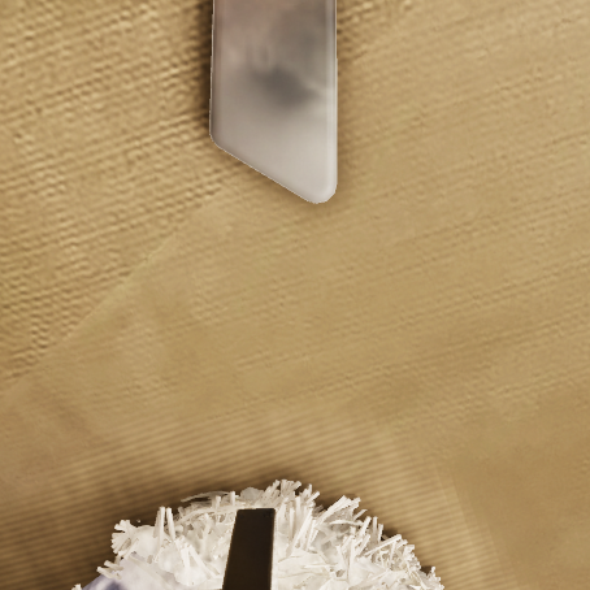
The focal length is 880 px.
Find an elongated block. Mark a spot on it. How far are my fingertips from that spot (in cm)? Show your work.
Where the fingertips would meet: at (455, 535), depth ≈ 17.0 cm
Elongated block: at (272, 39), depth ≈ 33.0 cm
Forward = object depth - fingertip depth = 33.0 - 17.0 = 16.0 cm
Right of the fingertips ≈ -4.5 cm
Down from the fingertips ≈ -16.0 cm
Total distance = √(forward² + right² + down²) = √(16.0² + (-4.5)² + (-16.0)²) = 23.1 cm
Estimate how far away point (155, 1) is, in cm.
33.7
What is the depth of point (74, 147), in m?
0.36
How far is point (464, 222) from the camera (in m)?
0.37
